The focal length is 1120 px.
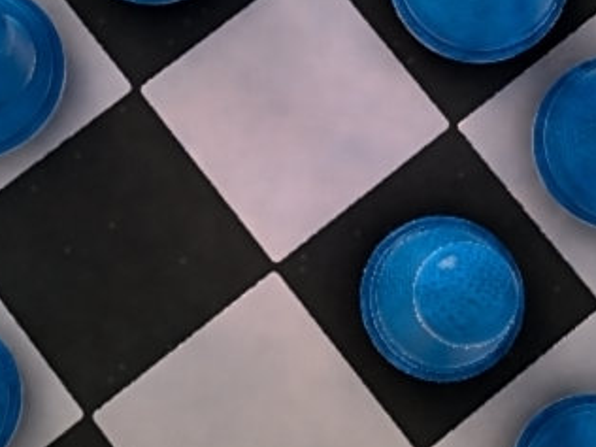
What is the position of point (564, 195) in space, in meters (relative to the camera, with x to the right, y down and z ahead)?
(0.025, -0.003, 0.103)

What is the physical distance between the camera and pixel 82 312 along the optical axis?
0.11m

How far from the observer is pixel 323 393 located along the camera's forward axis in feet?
0.34

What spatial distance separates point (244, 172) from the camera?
0.350ft

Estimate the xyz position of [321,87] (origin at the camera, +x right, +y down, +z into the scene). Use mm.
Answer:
(2, -13, 107)

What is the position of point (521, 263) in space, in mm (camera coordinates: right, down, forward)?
(21, 4, 106)

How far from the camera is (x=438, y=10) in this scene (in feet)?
0.33

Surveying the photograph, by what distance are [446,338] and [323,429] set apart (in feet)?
0.08

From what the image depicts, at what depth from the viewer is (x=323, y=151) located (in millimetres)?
107

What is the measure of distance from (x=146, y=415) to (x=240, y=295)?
1.4 cm

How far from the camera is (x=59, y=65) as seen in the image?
0.345 ft

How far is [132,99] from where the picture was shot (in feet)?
0.35

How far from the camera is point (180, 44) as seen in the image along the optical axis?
0.11 m

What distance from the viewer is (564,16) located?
0.11m

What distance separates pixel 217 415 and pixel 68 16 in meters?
0.04
